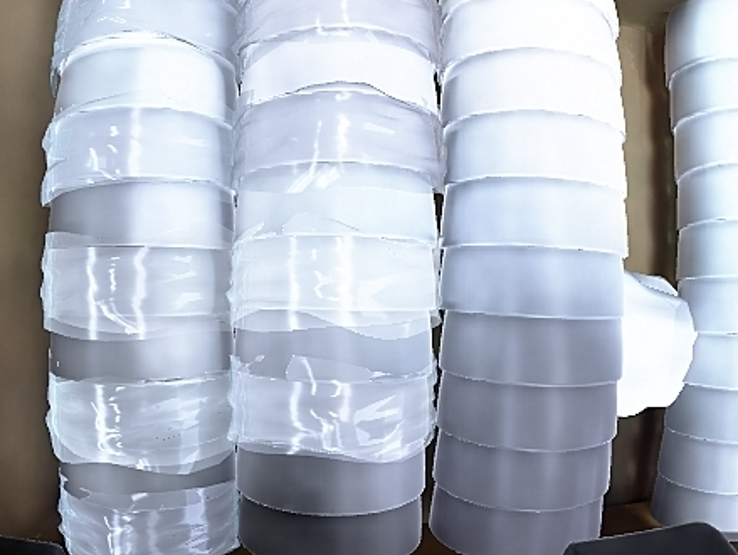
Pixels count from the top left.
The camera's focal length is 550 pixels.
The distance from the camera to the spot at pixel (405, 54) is 27.3 centimeters.
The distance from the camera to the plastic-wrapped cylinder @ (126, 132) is 24.6 centimeters.
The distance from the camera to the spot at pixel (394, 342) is 27.3 centimeters.
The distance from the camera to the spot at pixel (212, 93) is 28.2 centimeters.
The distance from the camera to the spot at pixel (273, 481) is 27.1 centimeters.
